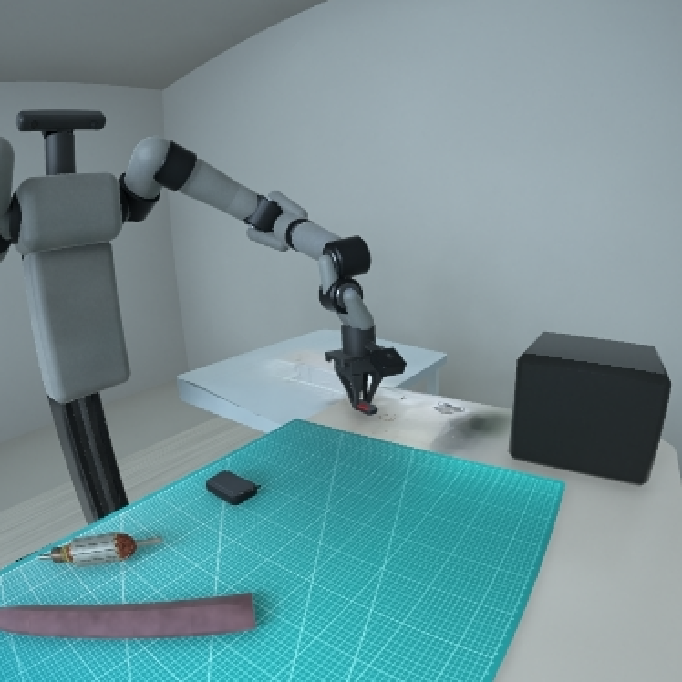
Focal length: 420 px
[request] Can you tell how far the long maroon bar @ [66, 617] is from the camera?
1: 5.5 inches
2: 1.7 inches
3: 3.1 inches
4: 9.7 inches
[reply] 4
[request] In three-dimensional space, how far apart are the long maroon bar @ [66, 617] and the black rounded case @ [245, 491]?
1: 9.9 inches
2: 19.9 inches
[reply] 1
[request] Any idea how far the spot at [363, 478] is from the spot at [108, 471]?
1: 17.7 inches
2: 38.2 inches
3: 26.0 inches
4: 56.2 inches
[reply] 3
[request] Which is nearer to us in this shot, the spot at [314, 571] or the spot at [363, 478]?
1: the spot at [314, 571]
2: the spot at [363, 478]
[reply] 1
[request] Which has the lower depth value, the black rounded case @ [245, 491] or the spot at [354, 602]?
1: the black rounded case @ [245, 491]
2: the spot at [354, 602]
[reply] 2
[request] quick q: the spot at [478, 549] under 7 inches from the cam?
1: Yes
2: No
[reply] 2
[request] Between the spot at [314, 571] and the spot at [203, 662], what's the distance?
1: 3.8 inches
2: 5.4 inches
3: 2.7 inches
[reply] 2
